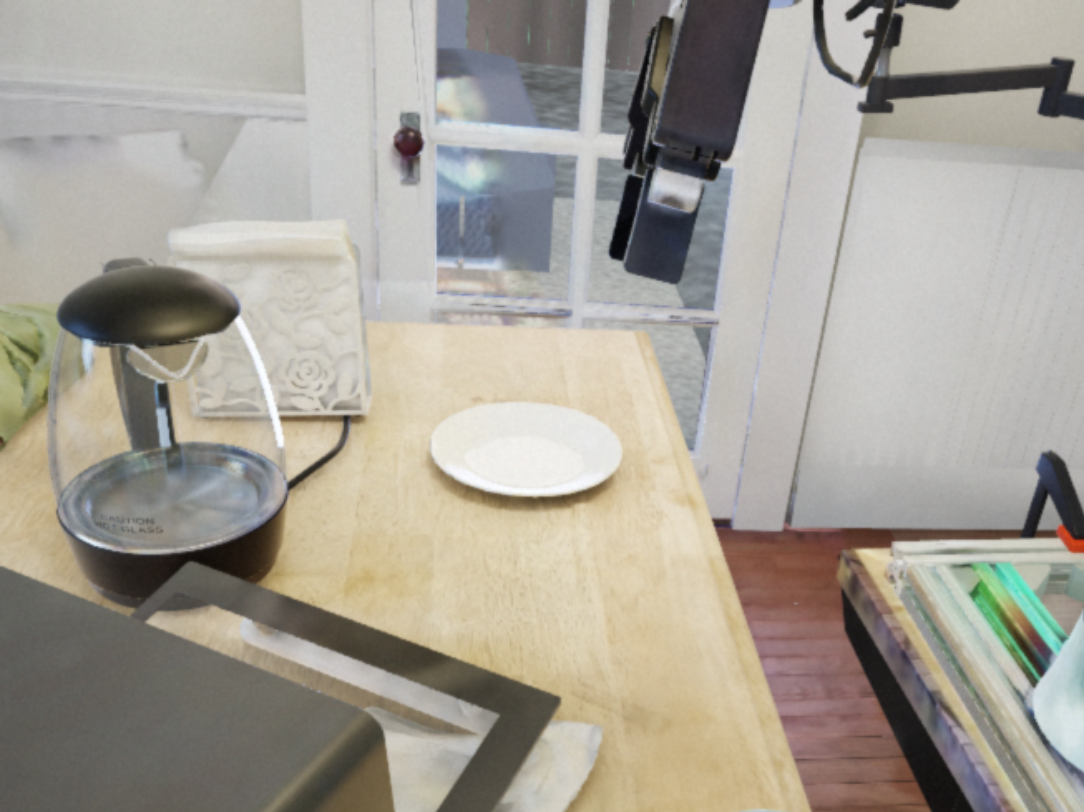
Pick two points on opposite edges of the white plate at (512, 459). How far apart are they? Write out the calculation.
Physical size: about 17.2 cm
Edges: (430, 449), (622, 449)
Size in the image = 622 - 430 = 192 px
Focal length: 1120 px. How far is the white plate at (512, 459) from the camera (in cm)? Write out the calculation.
Depth = focal length * physical size / size in the image = 1120 * 17.2 / 192 = 100.3 cm
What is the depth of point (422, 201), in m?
2.19
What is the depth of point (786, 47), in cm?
211.7
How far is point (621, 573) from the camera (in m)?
0.89
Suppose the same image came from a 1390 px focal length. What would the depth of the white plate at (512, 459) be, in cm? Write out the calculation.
Depth = focal length * physical size / size in the image = 1390 * 17.2 / 192 = 124.5 cm
